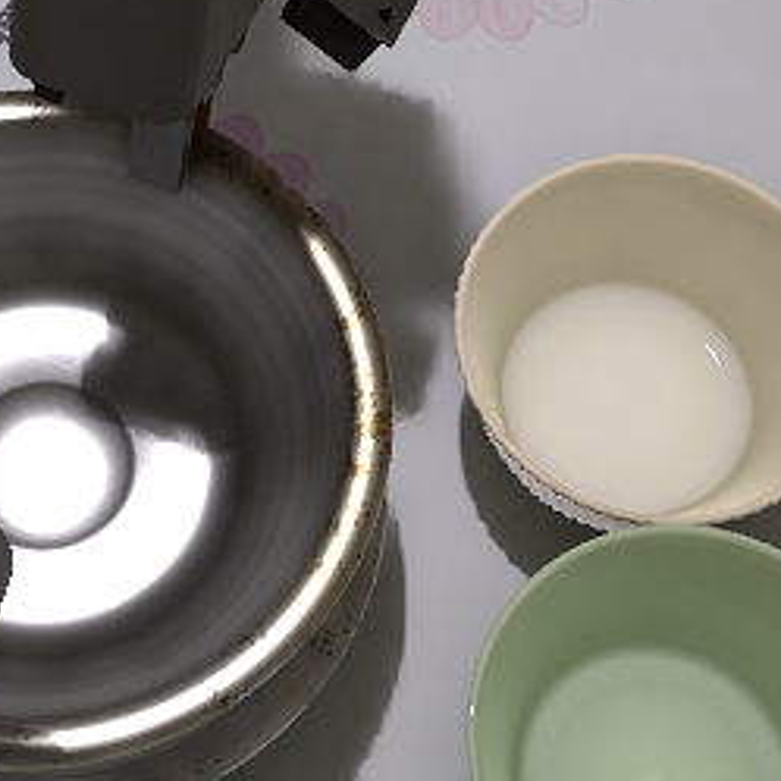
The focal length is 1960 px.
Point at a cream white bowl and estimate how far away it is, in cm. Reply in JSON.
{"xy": [694, 349], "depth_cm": 61.0}
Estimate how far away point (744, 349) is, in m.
0.604
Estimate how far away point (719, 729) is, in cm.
55.7
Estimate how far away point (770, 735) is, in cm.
55.5
